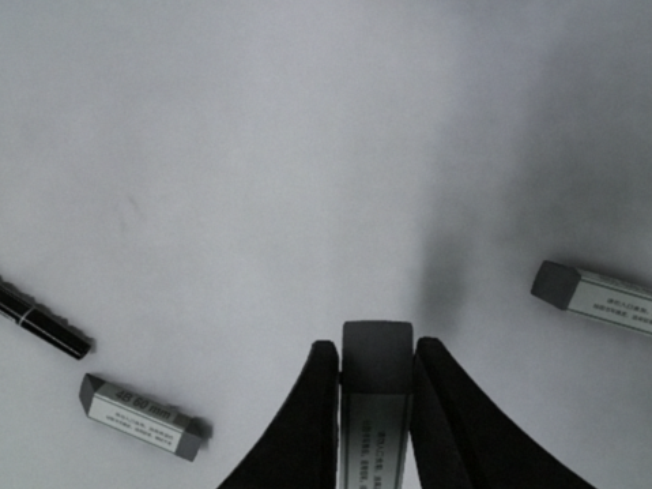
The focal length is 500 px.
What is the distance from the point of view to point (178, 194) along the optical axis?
8.32 inches

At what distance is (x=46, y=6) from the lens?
19.7 centimetres

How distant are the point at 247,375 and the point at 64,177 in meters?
0.117

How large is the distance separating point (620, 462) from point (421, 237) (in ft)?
0.452

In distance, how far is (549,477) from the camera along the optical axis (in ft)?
0.213

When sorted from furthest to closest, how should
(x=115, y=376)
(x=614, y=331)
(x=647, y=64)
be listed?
(x=115, y=376) > (x=614, y=331) > (x=647, y=64)

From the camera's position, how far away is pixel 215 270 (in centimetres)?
21.9

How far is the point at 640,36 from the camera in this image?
0.170 meters

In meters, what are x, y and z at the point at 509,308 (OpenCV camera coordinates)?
(0.077, 0.027, 0.205)

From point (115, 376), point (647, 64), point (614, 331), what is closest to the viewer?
point (647, 64)

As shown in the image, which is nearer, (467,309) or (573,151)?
(573,151)

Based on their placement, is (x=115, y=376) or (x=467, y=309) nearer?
(x=467, y=309)

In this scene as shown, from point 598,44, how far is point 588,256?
0.079 metres

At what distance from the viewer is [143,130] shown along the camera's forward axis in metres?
0.206

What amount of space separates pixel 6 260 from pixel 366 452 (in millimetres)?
197

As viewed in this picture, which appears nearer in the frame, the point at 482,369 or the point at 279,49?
the point at 279,49

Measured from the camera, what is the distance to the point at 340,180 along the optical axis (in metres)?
0.200

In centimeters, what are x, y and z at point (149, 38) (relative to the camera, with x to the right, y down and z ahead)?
(-6.8, -7.9, 19.5)

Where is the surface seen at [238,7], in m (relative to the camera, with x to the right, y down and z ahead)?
(-0.032, -0.087, 0.187)

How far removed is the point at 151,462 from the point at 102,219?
0.413ft

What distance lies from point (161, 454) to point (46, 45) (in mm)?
192

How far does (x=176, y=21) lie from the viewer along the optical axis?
0.629 ft

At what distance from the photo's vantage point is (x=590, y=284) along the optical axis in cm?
18.6
